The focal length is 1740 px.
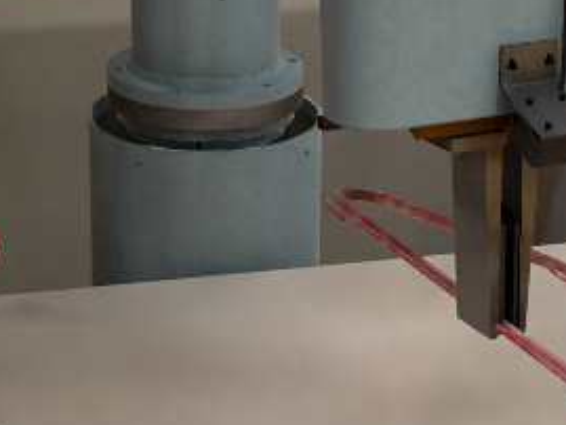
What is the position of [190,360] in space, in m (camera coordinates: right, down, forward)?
(-0.055, 0.088, 1.031)

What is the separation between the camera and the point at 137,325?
1.075 m

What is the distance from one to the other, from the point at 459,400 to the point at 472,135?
0.991 feet

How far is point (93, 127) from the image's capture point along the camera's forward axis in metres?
1.178

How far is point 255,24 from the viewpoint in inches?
45.13

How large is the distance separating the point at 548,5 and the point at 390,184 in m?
1.221

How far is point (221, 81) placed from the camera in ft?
3.764

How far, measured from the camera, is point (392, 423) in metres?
0.961

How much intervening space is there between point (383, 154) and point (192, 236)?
2.567 feet

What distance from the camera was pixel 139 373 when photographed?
3.330 ft

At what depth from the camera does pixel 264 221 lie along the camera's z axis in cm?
116.4

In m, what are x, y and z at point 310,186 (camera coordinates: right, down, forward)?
(0.019, -0.018, 1.191)

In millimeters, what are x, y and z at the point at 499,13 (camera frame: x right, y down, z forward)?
(88, -81, 702)

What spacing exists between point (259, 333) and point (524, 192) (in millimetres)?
354

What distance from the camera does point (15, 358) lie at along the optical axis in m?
1.031

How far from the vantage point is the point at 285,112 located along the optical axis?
45.94 inches
